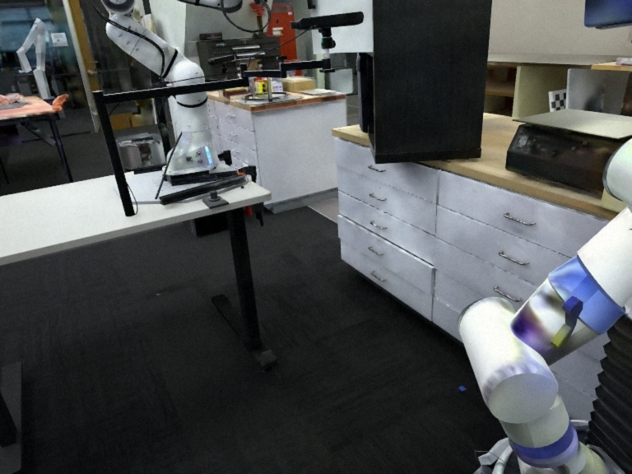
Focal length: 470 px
Query: What is the distance between the spot at pixel (494, 281) and the spot at pixel (84, 439), measured point to point? (Unit: feet) A rough figure will do. Return JSON.
Result: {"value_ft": 5}
Query: If I'm looking through this camera, how far away is the counter drawer at (471, 240)? (Unit: feet) A rough figure will do. Return JSON.
Result: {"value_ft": 6}
Query: What's the depth of the spot at pixel (28, 429) in this frame? (Unit: feet) A rough figure will do. Return JSON.
Result: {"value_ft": 6}
Query: Estimate, in the real 3D scene, the distance from the counter drawer at (471, 240) to the spot at pixel (196, 310). (Unit: feet) A rough figure will do. Return JSON.
Result: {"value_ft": 5}
Query: the depth at the spot at pixel (190, 428)? (Unit: feet) A rough figure will do. Return JSON.
Result: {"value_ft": 6}
Query: I'd like to know the distance between the spot at pixel (28, 429) and the spot at pixel (388, 180). (Unit: feet) A rough figure will do. Return JSON.
Result: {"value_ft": 6}
Query: The spot at pixel (196, 310) or the spot at pixel (84, 439), farther from camera? Return JSON.
Result: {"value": "spot at pixel (196, 310)"}
Query: Estimate the camera's range to the spot at pixel (475, 251). (Unit: feet) A rough figure will do. Return JSON.
Result: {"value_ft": 6}
